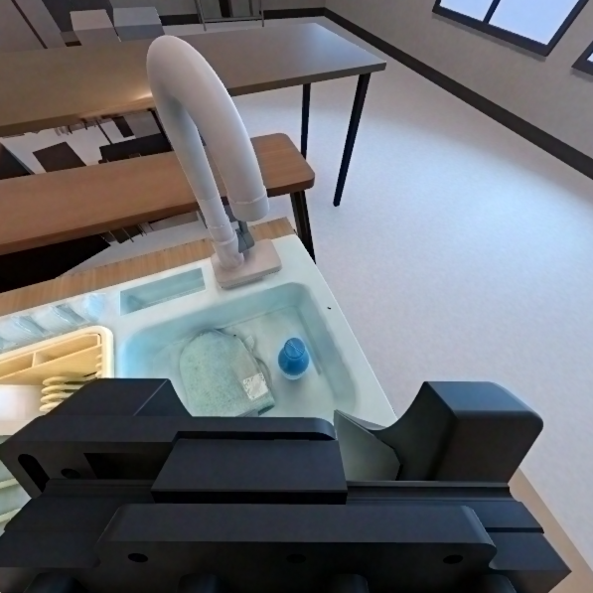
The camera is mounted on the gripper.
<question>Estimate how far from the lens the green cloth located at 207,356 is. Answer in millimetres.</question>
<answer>244</answer>
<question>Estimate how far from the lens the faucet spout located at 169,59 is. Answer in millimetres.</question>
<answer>83</answer>
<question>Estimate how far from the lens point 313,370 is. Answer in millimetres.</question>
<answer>255</answer>
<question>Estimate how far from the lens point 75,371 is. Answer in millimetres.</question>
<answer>213</answer>
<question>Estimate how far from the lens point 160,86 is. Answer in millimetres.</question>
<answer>100</answer>
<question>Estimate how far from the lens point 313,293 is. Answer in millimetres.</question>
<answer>243</answer>
